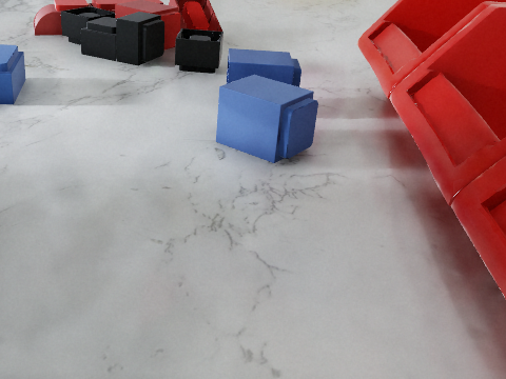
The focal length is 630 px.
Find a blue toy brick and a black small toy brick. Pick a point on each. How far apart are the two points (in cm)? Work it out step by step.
Blue toy brick: pixel (244, 106), depth ~ 31.9 cm
Black small toy brick: pixel (194, 51), depth ~ 44.2 cm
Difference in the image plane ~ 6.2 cm
Depth difference = 44.2 - 31.9 = 12.3 cm
Straight-line distance = sqrt(difference in the image plane**2 + depth difference**2) = sqrt(6.2**2 + 12.3**2) = 13.8 cm
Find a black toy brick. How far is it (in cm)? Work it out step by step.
Position in the image: (97, 45)
Opposite edges: (98, 18), (98, 57)
Span in pixels = 57 - 18 = 39 px
Physical span ~ 2.9 cm
Depth = focal length * physical span / span in pixels = 630 * 2.9 / 39 = 46.8 cm
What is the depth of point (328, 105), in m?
0.403
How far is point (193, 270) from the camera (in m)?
0.232
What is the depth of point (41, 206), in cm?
26.7
